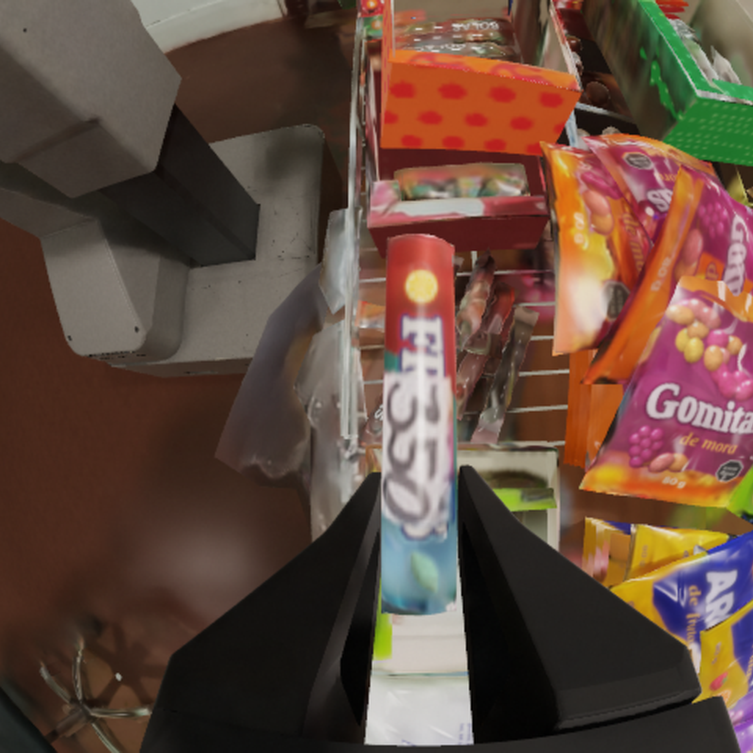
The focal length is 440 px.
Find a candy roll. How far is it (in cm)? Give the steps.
Location: (414, 350)
Edges: (383, 425), (456, 425)
Size in pixels = 456 - 383 = 73 px
Physical size ~ 1.9 cm
Distance from the camera = focal length * physical size / size in pixels = 440 * 1.9 / 73 = 11.5 cm
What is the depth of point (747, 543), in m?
0.183
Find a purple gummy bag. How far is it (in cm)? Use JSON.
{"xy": [712, 400], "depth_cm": 18.3}
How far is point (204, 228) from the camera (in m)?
0.629
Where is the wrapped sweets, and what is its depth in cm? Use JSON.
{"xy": [474, 184], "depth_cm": 28.0}
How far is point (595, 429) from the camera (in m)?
0.245
